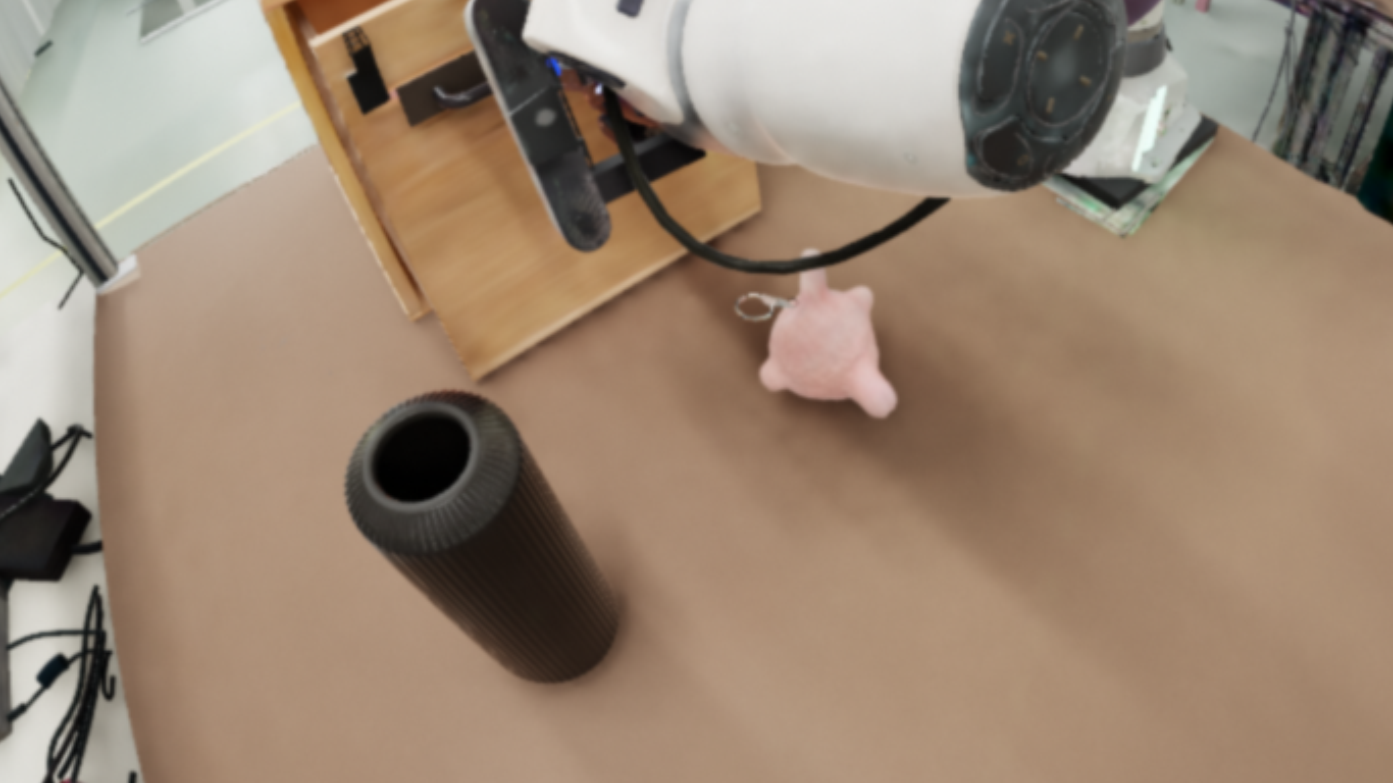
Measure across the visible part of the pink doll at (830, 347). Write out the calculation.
Real size ≈ 8.0 cm
Endpoints: (763, 364), (874, 337)
Size in the image = √((874 − 763)² + (364 − 337)²) = 114 px
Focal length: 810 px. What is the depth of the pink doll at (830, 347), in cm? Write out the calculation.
Distance from the camera = focal length × real size / size in the image = 810 × 8.0 / 114 = 56.8 cm
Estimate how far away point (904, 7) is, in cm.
19.2
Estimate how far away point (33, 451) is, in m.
0.606
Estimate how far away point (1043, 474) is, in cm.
53.6
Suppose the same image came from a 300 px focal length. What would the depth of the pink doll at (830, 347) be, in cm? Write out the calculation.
Distance from the camera = focal length × real size / size in the image = 300 × 8.0 / 114 = 21.1 cm
